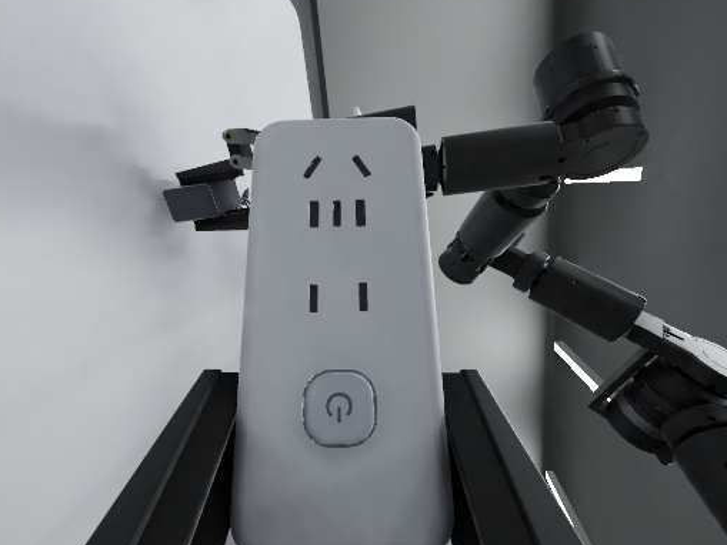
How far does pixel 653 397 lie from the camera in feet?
1.417

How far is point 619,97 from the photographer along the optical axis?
10.37 inches

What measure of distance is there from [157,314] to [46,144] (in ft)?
0.484

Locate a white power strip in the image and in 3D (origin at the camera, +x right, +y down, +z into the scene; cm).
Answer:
(322, 351), at (-1.0, 2.0, 8.1)

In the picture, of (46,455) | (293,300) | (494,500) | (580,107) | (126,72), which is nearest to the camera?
(494,500)

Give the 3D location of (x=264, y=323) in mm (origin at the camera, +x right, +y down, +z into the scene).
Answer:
(-25, 13, 83)

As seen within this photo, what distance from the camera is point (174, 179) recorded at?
346 mm

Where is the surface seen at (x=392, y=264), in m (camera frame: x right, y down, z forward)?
(0.007, -0.001, 0.089)

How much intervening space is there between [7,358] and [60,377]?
3.3cm

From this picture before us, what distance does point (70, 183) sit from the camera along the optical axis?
9.24 inches

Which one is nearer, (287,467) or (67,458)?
(287,467)

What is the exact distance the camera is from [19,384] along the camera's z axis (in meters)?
0.185

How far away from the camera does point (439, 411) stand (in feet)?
0.252

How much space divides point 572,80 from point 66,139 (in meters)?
0.377

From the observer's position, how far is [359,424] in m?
0.074

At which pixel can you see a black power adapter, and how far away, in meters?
(182, 200), 0.302 meters

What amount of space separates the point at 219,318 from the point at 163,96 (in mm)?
240

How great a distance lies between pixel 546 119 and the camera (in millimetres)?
295

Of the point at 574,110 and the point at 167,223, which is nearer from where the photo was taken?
the point at 574,110
